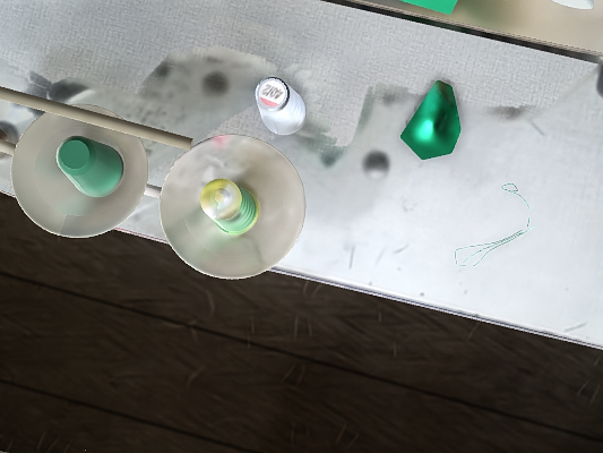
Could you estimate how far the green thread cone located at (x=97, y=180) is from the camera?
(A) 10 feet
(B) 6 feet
B
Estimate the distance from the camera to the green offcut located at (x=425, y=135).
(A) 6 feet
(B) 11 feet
A
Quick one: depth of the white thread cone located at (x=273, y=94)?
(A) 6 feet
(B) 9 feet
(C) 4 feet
A
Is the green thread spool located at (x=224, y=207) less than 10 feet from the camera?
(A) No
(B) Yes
B
